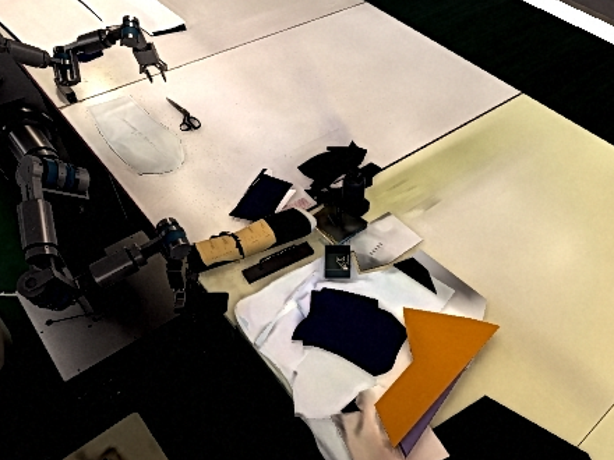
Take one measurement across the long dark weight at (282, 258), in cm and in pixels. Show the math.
True size ≈ 25.2 cm
Edges: (244, 276), (309, 246)
Size in the image = √((309 − 244)² + (276 − 246)²) = 72 px
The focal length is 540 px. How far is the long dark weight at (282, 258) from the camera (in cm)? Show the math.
Distance from the camera = focal length × true size ÷ size in the image = 540 × 25.2 ÷ 72 = 189.0 cm
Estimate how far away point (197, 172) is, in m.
2.171
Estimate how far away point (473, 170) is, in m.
2.283
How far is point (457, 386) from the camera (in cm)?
161.6
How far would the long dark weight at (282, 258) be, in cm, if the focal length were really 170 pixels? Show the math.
Distance from the camera = focal length × true size ÷ size in the image = 170 × 25.2 ÷ 72 = 59.5 cm
